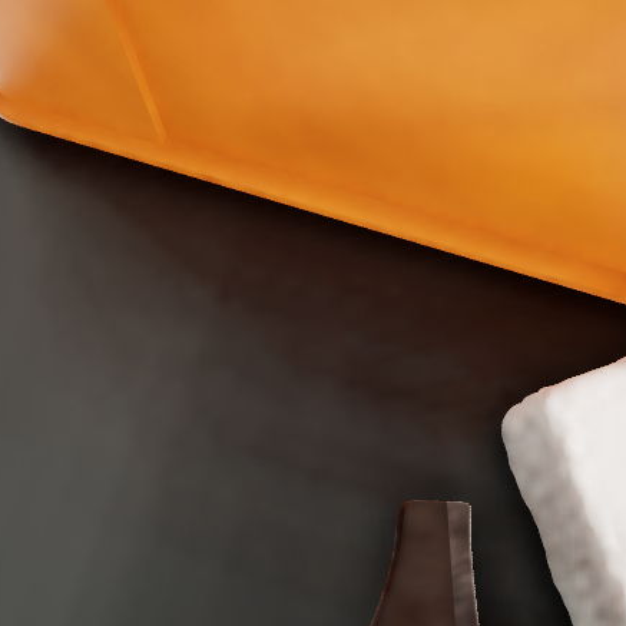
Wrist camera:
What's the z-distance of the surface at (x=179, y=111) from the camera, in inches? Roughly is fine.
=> 5 in
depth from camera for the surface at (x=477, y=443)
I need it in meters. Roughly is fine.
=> 0.14 m
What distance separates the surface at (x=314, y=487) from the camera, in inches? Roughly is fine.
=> 5 in
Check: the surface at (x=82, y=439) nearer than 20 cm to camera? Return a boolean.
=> true
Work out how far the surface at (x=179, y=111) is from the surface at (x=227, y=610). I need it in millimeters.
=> 63 mm
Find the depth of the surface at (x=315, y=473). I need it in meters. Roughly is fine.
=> 0.13 m
